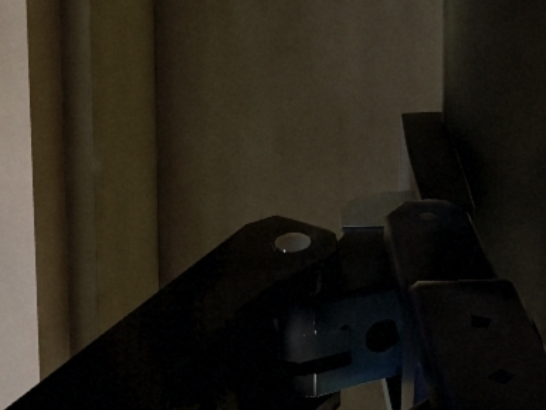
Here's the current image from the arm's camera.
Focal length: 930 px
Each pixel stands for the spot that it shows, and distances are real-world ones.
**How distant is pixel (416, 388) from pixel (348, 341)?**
They're about 2.1 cm apart.

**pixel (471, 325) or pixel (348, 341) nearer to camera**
Pixel (471, 325), by the look of it.

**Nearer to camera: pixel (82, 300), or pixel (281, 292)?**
Should be pixel (281, 292).

